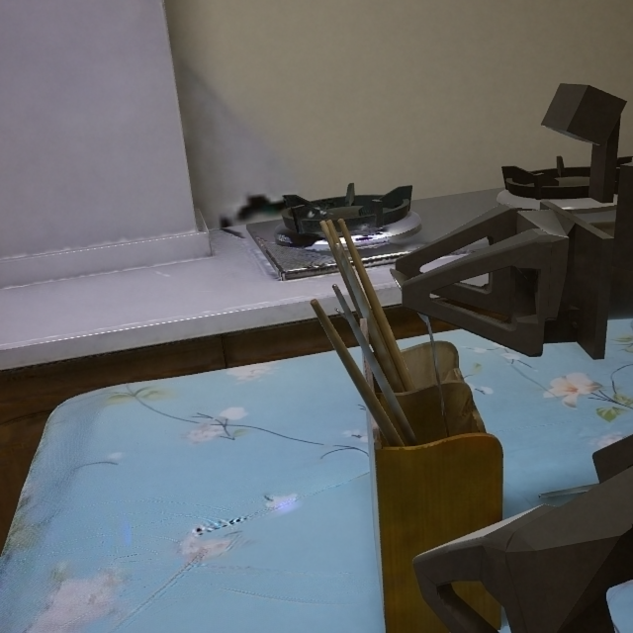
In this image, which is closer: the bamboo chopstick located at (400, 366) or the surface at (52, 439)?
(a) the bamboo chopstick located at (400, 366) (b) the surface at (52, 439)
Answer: a
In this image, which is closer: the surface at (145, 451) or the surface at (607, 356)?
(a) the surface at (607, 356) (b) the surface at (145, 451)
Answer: b
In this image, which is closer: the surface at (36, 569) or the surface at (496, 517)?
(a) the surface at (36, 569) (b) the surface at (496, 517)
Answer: b
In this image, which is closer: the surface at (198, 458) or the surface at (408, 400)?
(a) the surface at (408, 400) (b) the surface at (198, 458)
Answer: a
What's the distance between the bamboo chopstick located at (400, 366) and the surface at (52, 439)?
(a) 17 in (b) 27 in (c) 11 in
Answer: a
